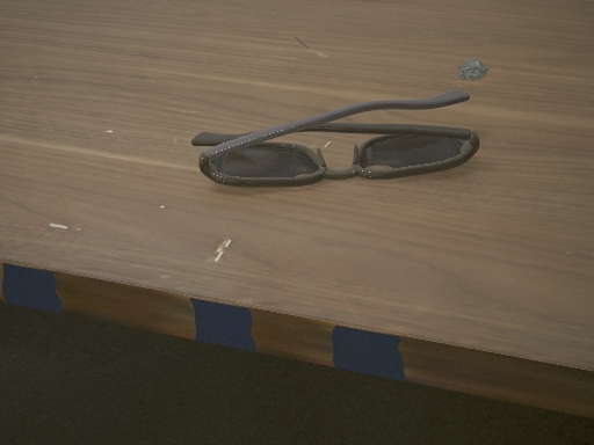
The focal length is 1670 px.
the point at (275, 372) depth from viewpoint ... 225 centimetres
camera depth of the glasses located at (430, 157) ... 83 centimetres
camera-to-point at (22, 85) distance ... 95 centimetres
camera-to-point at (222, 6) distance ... 105 centimetres
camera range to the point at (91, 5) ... 106 centimetres
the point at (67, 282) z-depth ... 76 centimetres
